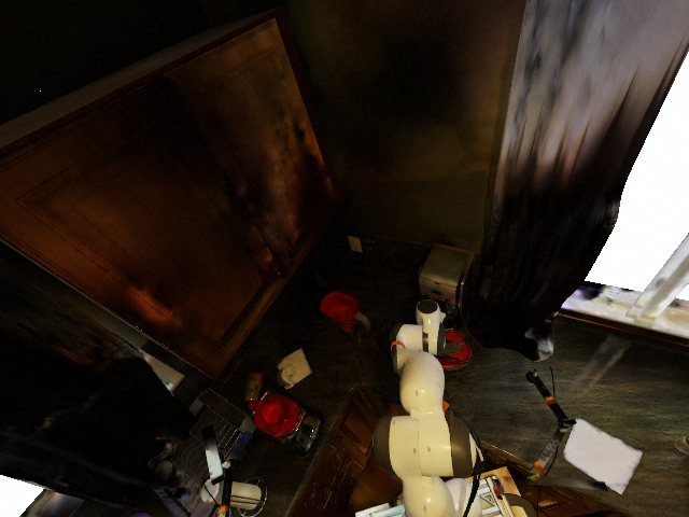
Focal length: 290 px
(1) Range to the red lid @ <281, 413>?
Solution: 1153mm
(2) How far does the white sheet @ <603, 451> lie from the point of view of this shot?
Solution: 985mm
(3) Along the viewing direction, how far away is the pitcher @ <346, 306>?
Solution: 1452mm
